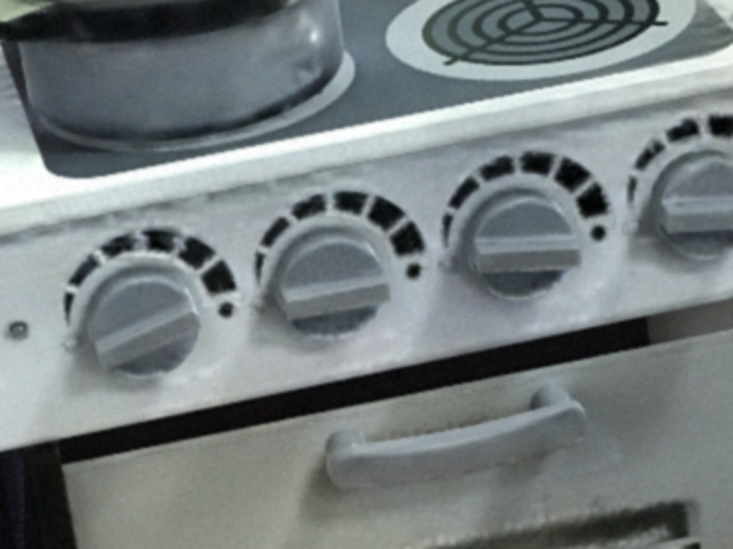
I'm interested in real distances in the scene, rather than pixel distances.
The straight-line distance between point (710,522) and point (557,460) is 0.07 m.
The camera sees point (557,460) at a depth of 1.41 m.
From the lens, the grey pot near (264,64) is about 1.33 m away.
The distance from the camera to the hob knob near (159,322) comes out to 1.32 m.
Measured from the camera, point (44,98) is 1.35 m away.
